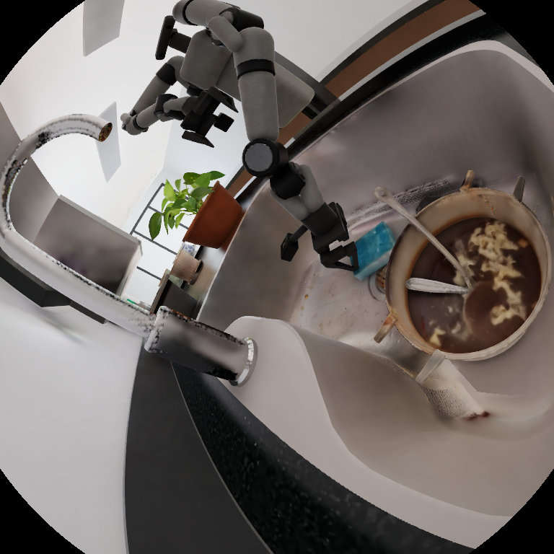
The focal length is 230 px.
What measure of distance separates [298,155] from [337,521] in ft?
1.750

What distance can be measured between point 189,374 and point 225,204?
0.443m

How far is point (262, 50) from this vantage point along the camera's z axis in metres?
0.238

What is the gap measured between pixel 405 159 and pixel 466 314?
28.2cm

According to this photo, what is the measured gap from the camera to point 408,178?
36.6 centimetres

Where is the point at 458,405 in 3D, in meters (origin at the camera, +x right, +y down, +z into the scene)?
(0.217, 0.154, 0.187)

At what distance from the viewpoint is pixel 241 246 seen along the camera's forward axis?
0.563 m

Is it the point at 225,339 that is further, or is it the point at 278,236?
the point at 278,236

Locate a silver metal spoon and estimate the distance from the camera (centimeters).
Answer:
(431,286), 26.5 centimeters

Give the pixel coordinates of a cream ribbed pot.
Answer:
[187,263]

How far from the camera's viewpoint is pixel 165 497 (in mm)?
102

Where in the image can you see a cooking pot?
(506,271)

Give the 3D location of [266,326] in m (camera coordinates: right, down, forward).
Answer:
(-0.010, 0.049, 0.226)

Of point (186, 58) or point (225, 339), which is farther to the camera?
point (186, 58)

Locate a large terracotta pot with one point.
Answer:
(219,213)

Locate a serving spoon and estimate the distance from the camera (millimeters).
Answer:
(404, 212), 297 millimeters

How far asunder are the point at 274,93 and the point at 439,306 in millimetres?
396

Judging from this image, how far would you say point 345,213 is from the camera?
541 mm

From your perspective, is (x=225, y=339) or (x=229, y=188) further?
(x=229, y=188)

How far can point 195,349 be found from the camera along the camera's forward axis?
0.185 metres

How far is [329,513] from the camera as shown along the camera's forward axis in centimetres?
7.5

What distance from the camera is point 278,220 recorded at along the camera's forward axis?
0.615 meters
